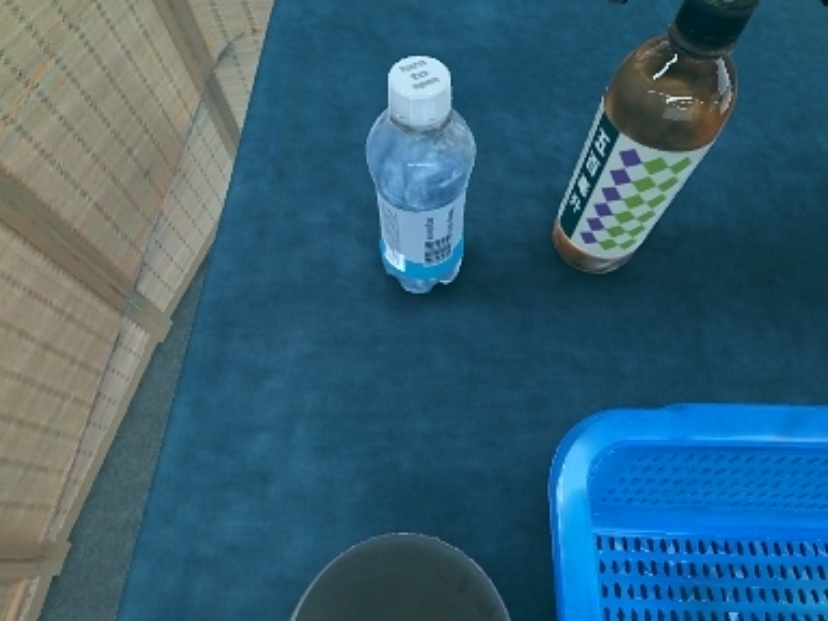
How wide must the gripper open to fit around the brown tea bottle at (669, 139)? Measure in cm.
Approx. 6.1 centimetres.
Give the depth of the brown tea bottle at (669, 139) relative to the camera. Measure in cm.
Approx. 24.1 centimetres.
How far are the brown tea bottle at (669, 139) and the clear water bottle at (412, 227) from each other? Measure in cm.
Approx. 14.4 centimetres.
Tell me the distance from the camera to the clear water bottle at (412, 227). Measure in cm.
Approx. 28.0 centimetres.
